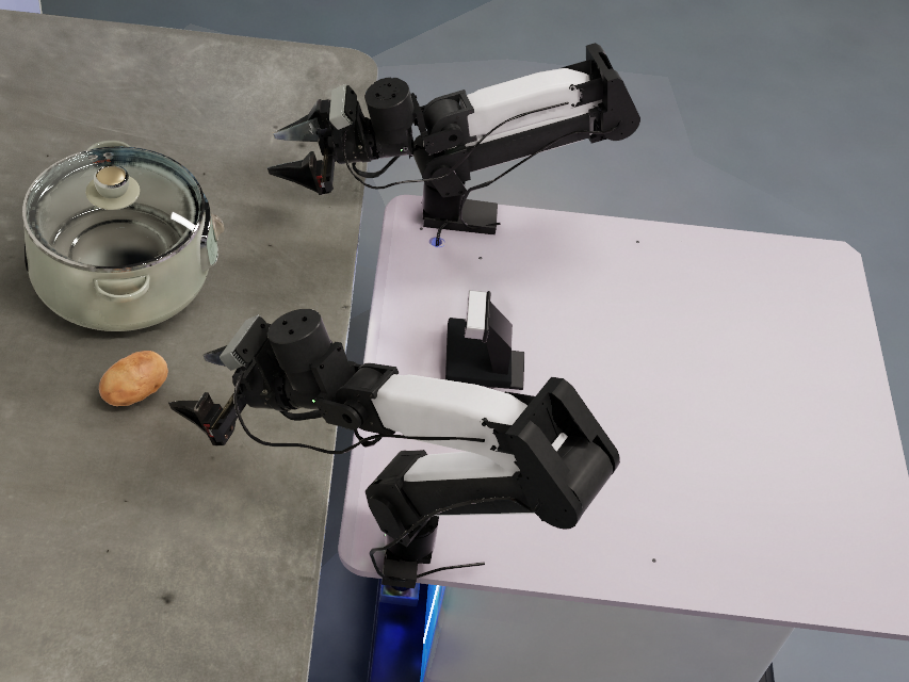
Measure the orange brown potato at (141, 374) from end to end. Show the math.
True size ≈ 9.3 cm
Opposite edges: (100, 395), (166, 362)
Apparent size = sqrt((166 - 100)^2 + (395 - 362)^2) = 74 px
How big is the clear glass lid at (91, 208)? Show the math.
True size ≈ 23.7 cm
Opposite edges: (22, 208), (204, 208)
Apparent size = 204 - 22 = 182 px
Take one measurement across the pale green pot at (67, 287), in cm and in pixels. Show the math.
True size ≈ 25.0 cm
Opposite edges: (31, 284), (218, 254)
Apparent size = sqrt((218 - 31)^2 + (284 - 254)^2) = 189 px
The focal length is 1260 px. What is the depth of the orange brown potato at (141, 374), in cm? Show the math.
Depth = focal length * true size / apparent size = 1260 * 9.3 / 74 = 158.4 cm
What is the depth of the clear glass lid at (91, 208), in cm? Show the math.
Depth = focal length * true size / apparent size = 1260 * 23.7 / 182 = 164.1 cm
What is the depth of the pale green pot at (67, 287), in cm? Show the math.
Depth = focal length * true size / apparent size = 1260 * 25.0 / 189 = 166.7 cm
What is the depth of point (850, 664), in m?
2.308
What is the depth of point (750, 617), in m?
1.487
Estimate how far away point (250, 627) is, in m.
1.435
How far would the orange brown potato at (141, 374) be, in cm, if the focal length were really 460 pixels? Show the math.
Depth = focal length * true size / apparent size = 460 * 9.3 / 74 = 57.8 cm
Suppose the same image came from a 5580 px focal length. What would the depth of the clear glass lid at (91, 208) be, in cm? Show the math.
Depth = focal length * true size / apparent size = 5580 * 23.7 / 182 = 726.6 cm
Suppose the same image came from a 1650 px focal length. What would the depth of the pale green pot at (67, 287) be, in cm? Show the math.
Depth = focal length * true size / apparent size = 1650 * 25.0 / 189 = 218.3 cm
